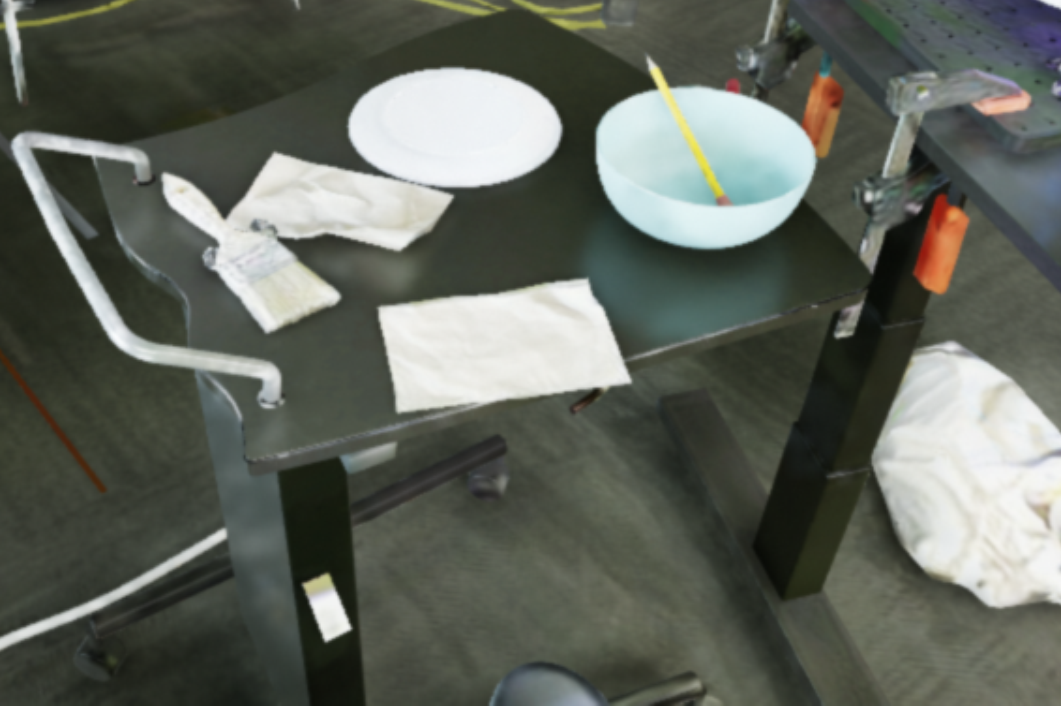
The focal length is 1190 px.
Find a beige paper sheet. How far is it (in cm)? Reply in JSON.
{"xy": [435, 351], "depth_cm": 84.6}
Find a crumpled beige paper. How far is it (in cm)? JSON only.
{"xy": [340, 201], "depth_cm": 97.0}
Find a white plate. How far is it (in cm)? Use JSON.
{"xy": [398, 139], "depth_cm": 103.5}
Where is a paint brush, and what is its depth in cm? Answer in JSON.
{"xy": [257, 279], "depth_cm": 88.9}
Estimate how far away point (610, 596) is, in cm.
151.1
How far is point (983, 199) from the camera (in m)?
0.827
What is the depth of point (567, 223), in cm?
96.4
